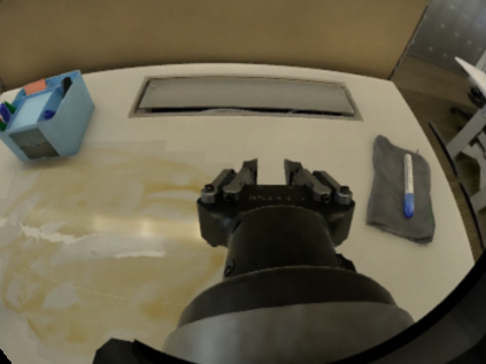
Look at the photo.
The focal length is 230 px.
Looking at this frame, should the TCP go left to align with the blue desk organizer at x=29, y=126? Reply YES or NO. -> YES
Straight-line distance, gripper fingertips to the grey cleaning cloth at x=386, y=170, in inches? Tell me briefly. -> Looks like 10.6 inches.
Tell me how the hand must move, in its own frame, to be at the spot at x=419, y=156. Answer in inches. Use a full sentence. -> The gripper should go 13.4 inches right, 2.0 inches down and 6.7 inches forward.
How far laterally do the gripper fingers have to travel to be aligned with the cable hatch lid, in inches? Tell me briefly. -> 1.3 inches left or so.
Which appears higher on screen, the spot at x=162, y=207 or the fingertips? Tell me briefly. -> The fingertips are higher in the photo.
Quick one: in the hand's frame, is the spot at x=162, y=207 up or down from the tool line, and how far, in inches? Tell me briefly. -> Move 3.4 inches down.
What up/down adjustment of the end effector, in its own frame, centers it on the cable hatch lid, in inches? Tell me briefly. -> 2.3 inches up.
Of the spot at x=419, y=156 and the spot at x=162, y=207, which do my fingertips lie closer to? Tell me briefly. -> The spot at x=162, y=207 is the closer one.
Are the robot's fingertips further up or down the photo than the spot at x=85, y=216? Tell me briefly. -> The robot's fingertips are further up in the photo.
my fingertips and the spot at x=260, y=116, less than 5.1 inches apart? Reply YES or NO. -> NO
